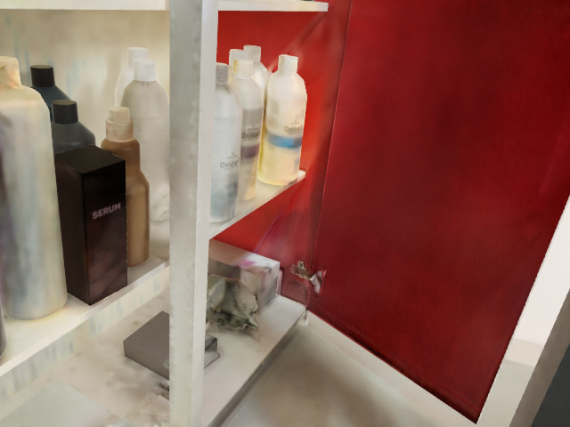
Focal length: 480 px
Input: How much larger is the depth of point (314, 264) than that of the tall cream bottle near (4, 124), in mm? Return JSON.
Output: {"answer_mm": 705}
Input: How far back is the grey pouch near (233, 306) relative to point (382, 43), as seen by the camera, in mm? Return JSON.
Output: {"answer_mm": 193}
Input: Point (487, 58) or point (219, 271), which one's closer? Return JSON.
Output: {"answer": "point (487, 58)"}
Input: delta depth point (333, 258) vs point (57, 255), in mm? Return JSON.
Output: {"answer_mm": 556}
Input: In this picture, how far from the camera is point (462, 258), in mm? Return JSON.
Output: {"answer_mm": 881}
